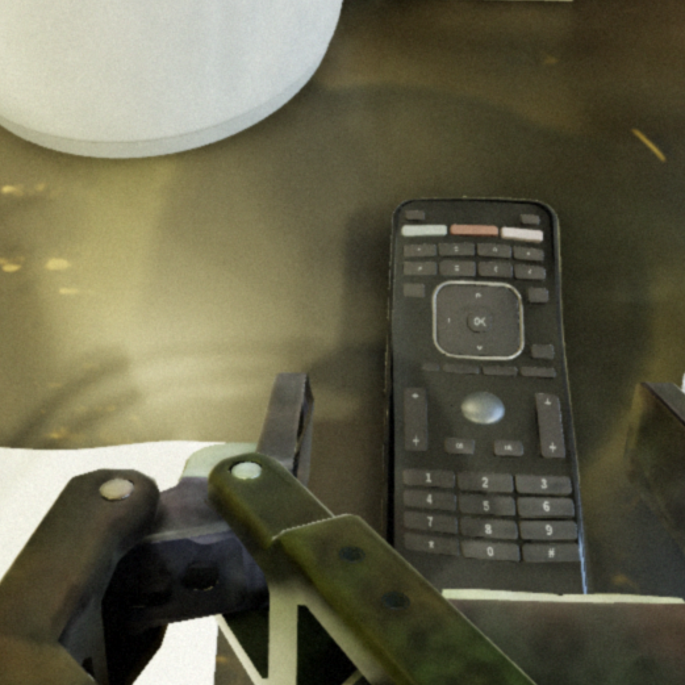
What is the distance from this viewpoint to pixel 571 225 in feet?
0.93

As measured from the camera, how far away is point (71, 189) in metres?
0.29

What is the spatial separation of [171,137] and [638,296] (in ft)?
0.56

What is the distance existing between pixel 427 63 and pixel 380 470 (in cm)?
17.2

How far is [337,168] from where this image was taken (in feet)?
0.96

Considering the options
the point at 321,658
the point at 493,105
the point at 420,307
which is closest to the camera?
the point at 321,658

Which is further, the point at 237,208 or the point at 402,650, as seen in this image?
the point at 237,208

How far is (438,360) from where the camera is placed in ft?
0.76

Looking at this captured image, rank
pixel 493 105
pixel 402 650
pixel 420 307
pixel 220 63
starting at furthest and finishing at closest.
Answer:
pixel 493 105 → pixel 220 63 → pixel 420 307 → pixel 402 650

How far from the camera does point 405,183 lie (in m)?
0.29

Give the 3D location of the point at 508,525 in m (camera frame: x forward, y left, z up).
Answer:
(0.207, -0.042, -0.047)

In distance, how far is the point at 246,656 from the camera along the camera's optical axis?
0.12 m

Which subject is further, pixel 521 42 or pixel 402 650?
pixel 521 42

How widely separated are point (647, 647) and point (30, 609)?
2.75 inches

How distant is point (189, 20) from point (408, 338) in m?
0.12

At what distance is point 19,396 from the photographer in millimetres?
246

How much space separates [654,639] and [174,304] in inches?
7.79

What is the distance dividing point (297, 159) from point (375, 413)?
4.14 inches

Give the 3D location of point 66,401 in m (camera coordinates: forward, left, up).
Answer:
(0.245, 0.085, -0.018)

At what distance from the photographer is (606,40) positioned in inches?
12.94

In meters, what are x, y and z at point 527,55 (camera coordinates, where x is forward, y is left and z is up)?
(0.324, -0.074, 0.115)

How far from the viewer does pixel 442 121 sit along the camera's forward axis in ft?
1.00

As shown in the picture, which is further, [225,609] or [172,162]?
[172,162]
